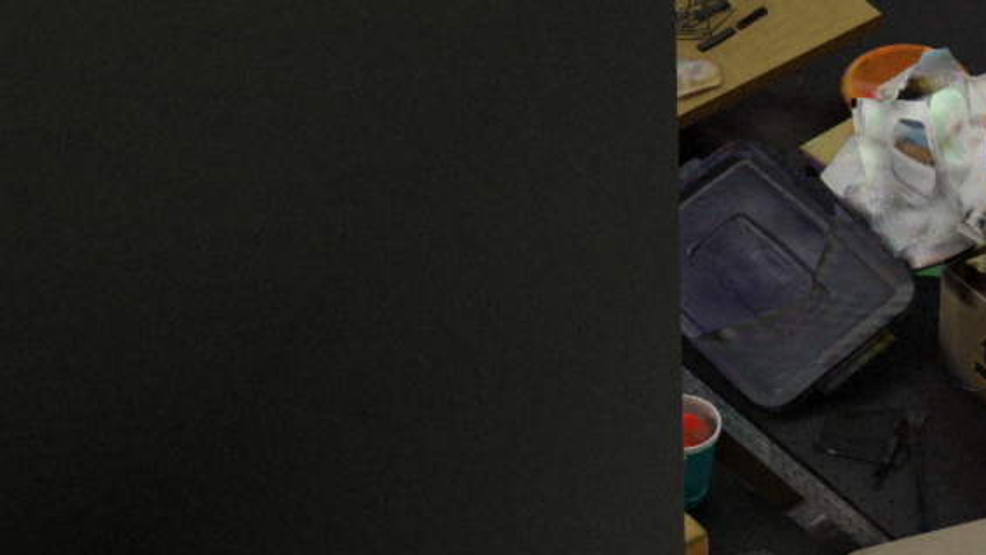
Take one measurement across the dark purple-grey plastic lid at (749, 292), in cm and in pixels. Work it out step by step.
Real size: about 26.7 cm
Endpoints: (694, 351), (835, 202)
Apparent size = sqrt((835 - 694)^2 + (351 - 202)^2) = 205 px
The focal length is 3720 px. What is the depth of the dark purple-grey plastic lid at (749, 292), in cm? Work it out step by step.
Distance = focal length * real size / apparent size = 3720 * 26.7 / 205 = 484.5 cm
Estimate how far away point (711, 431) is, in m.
4.508
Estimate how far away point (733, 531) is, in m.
4.533
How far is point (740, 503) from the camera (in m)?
4.566
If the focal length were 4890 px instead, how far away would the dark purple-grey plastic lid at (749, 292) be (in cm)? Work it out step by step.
Distance = focal length * real size / apparent size = 4890 * 26.7 / 205 = 636.9 cm
